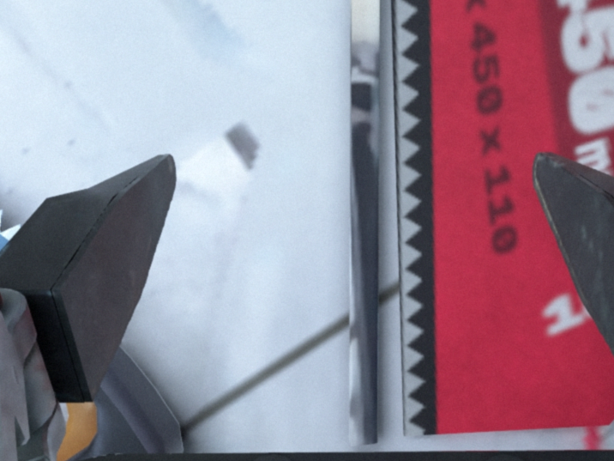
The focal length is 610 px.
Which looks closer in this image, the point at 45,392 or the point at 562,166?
the point at 45,392

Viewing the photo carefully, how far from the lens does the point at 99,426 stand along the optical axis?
18.2 centimetres

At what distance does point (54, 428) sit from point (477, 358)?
0.487ft

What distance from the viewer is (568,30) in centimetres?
19.3

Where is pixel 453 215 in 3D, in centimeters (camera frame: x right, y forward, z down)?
(4.8, 19.8, -0.5)

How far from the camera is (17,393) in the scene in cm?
6.3

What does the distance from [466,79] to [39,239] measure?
0.149 m

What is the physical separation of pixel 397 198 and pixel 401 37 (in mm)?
52

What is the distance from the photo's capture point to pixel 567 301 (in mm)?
196

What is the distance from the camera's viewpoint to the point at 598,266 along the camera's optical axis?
0.099 meters

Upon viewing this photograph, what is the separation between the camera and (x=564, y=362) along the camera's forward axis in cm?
19.7

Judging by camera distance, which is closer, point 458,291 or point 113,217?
point 113,217

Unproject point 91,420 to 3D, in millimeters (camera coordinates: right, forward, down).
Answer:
(-65, 185, 57)

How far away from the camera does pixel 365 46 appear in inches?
7.62

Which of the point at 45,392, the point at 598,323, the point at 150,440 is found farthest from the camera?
the point at 150,440

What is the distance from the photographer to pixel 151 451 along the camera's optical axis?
180 mm
